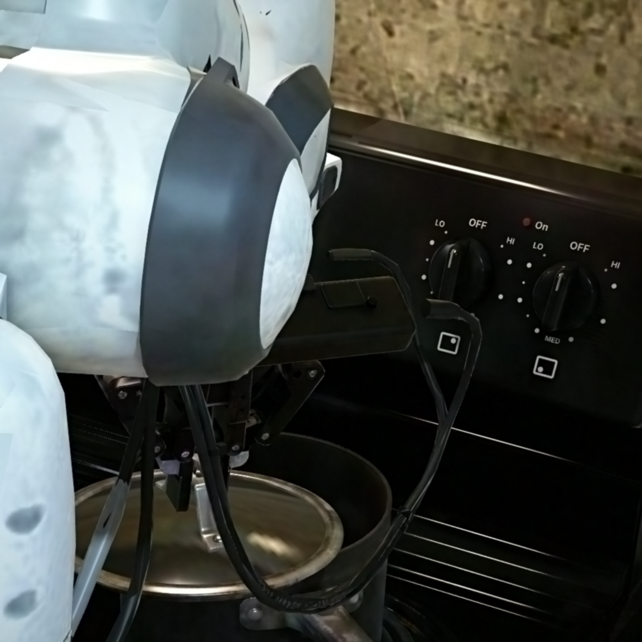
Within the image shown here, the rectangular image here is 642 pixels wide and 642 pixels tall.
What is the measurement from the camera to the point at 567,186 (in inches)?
68.56

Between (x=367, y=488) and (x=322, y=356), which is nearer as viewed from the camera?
(x=322, y=356)

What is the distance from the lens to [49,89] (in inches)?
34.56

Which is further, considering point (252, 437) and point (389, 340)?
point (252, 437)

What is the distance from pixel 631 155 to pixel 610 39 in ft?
0.274

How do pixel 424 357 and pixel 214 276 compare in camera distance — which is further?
pixel 424 357

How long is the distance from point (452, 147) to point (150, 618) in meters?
0.403

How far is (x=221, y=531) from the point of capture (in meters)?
1.278

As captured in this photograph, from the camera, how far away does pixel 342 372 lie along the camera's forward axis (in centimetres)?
189.2

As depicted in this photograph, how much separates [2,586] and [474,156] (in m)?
0.999

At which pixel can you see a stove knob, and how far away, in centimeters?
(575, 289), 172.8 centimeters

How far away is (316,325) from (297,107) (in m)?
0.140

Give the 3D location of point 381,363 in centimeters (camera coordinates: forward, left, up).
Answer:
(187.5, -4.4, -3.1)

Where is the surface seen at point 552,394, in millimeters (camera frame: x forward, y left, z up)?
(1748, -157, -50)

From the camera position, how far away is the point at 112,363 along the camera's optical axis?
2.909 ft

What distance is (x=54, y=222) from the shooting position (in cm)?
85.8

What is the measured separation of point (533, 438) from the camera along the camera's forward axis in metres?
1.823

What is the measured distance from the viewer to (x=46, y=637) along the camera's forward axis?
84.7 cm
